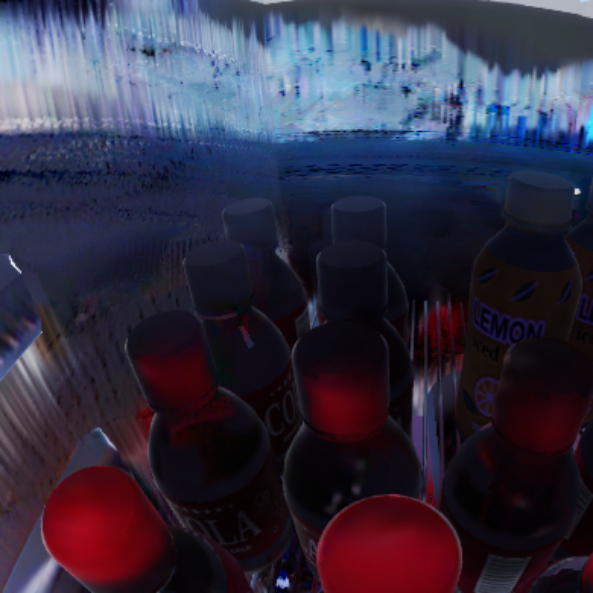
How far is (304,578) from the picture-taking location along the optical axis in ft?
0.972

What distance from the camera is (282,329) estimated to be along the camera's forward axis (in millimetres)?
249

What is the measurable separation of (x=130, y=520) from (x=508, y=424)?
0.321ft

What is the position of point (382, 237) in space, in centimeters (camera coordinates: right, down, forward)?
(4.1, -2.9, 22.1)

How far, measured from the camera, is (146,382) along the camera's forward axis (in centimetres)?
13.8

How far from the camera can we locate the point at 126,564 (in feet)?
0.262

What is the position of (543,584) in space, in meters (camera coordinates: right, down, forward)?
(0.064, 0.075, 0.089)

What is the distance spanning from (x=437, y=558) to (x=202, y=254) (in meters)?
0.152

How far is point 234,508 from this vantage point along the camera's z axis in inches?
6.14

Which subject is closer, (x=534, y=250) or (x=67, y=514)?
(x=67, y=514)

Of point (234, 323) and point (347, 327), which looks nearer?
point (347, 327)

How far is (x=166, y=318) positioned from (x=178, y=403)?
29 mm

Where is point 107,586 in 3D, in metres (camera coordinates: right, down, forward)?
(-0.045, 0.060, 0.080)

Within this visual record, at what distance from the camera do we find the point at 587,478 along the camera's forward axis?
132 millimetres

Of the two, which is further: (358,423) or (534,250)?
(534,250)

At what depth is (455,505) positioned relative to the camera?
0.129 m

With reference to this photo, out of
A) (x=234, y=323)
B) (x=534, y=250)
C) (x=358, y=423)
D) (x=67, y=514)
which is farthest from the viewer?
(x=234, y=323)

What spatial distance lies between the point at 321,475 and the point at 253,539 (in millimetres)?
64

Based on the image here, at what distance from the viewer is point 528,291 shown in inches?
6.69

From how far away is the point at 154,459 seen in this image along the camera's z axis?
0.510ft

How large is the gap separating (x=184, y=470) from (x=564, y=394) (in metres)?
0.124

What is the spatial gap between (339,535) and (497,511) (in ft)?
0.229

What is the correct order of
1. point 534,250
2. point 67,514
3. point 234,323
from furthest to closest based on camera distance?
point 234,323 → point 534,250 → point 67,514
